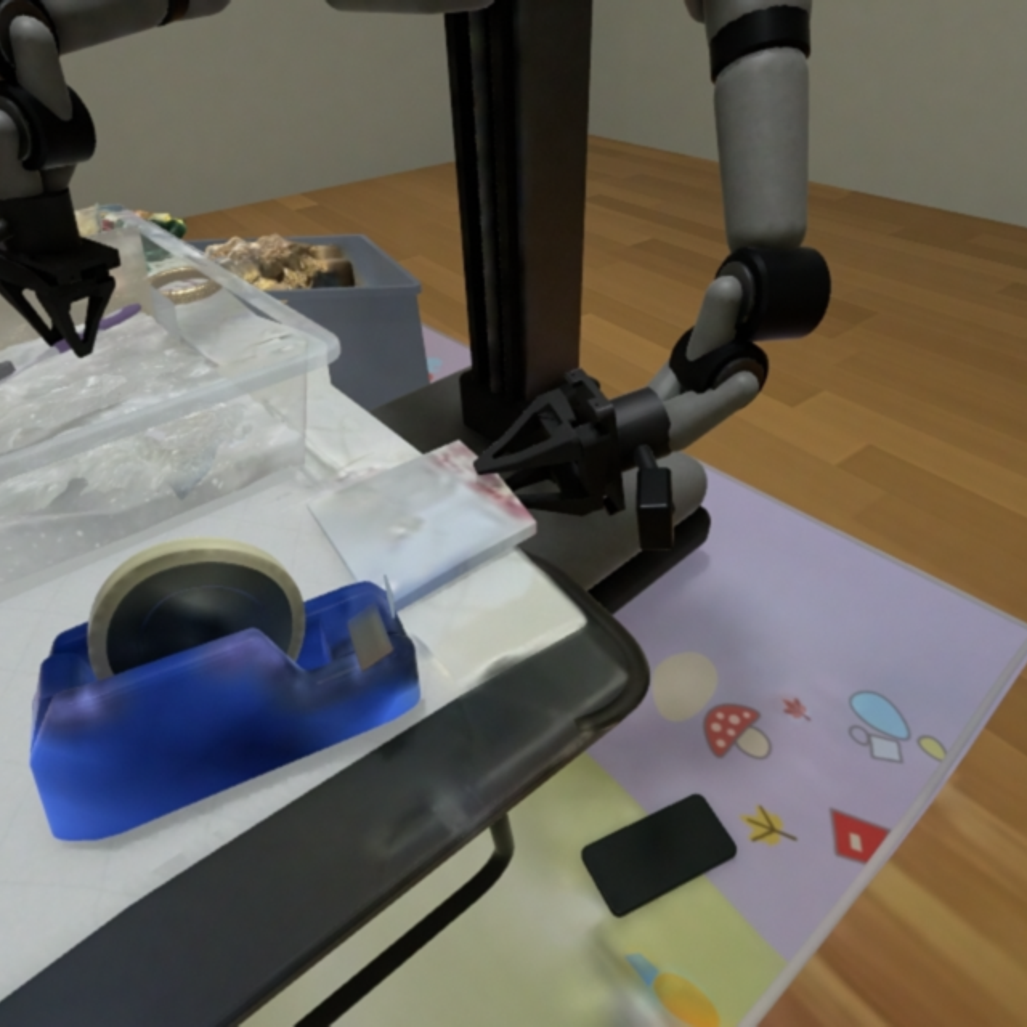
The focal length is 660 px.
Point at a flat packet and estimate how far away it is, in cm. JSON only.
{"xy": [400, 528], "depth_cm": 45.5}
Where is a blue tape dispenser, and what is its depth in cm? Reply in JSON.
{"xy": [230, 671], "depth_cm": 28.6}
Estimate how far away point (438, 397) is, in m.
1.030
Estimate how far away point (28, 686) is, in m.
0.375
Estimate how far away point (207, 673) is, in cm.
28.2
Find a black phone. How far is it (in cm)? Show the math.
Pixel: (655, 849)
Opposite edges: (596, 885), (720, 820)
Apparent size = √((720 - 596)² + (885 - 820)²) = 140 px
True size ≈ 14.9 cm
Depth = focal length · true size / apparent size = 660 · 14.9 / 140 = 70.2 cm
